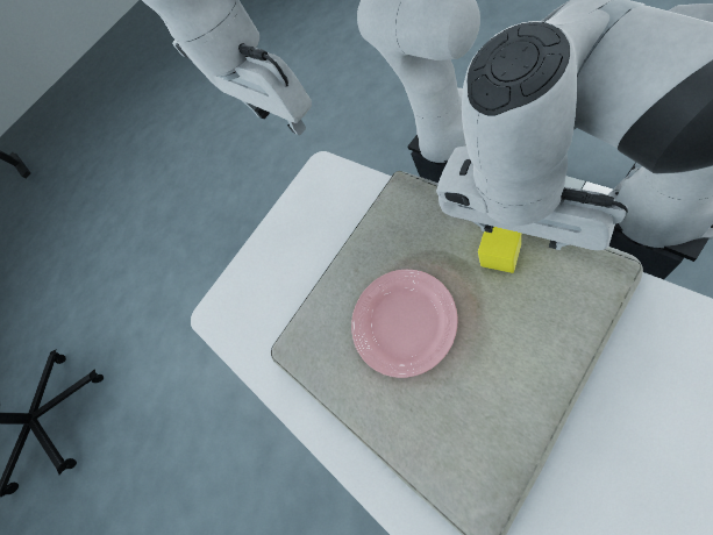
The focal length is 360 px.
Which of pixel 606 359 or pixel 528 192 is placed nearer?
pixel 528 192

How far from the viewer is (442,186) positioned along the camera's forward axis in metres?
0.404

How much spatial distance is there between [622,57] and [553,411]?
47.5cm

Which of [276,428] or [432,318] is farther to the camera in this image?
[276,428]

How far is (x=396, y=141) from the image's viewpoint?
1883 millimetres

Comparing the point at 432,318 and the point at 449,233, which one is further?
the point at 449,233

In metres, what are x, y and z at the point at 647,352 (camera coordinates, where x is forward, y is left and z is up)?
(0.547, -0.461, -0.134)

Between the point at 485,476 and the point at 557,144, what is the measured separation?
48.5 cm

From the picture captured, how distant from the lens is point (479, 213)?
0.444m

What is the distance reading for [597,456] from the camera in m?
0.527

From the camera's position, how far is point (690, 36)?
0.735 ft

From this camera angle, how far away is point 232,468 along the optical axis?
1.535 m

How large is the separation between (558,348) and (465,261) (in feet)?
0.698

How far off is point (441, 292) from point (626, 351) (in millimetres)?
305

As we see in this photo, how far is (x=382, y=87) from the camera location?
208.9cm

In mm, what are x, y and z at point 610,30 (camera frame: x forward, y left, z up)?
(251, -190, 177)

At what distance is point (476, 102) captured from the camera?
0.259 metres
